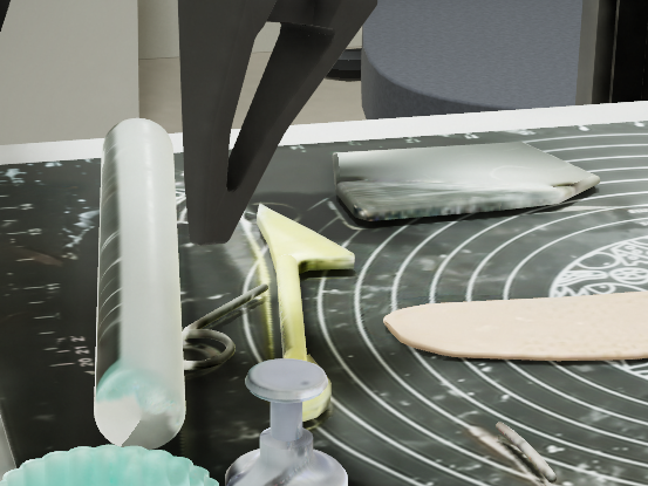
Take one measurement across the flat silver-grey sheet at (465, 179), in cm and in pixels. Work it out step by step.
Actual span ≈ 10.3 cm
Opposite edges: (335, 187), (590, 172)
Apparent span = √((590 - 335)² + (187 - 172)²) = 255 px
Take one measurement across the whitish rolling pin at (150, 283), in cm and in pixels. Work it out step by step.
Actual span ≈ 2.7 cm
Opposite edges: (97, 283), (179, 283)
Apparent span = 179 - 97 = 82 px
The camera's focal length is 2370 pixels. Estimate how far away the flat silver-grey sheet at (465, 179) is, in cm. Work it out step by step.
Depth = focal length · actual span / apparent span = 2370 · 10.3 / 255 = 95.7 cm
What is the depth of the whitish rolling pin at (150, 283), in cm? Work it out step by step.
Depth = focal length · actual span / apparent span = 2370 · 2.7 / 82 = 78.0 cm
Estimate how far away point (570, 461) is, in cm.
72.0
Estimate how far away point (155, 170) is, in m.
0.850
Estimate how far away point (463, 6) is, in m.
2.026
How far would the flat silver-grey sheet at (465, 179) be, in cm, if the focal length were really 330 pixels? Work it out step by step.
Depth = focal length · actual span / apparent span = 330 · 10.3 / 255 = 13.3 cm
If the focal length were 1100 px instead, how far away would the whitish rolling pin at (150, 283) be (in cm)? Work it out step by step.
Depth = focal length · actual span / apparent span = 1100 · 2.7 / 82 = 36.2 cm
